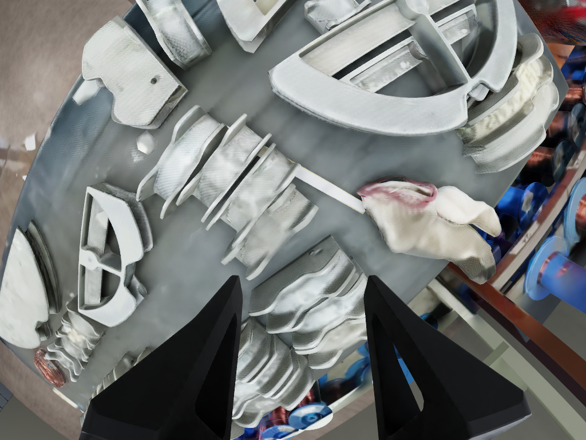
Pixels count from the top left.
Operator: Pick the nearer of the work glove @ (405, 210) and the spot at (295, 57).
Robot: The spot at (295, 57).
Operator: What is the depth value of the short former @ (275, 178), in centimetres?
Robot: 23.4cm.
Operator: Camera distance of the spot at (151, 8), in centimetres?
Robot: 17.7cm.
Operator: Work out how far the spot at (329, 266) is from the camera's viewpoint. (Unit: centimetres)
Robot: 23.2cm.
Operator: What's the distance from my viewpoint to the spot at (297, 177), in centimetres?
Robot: 26.6cm.
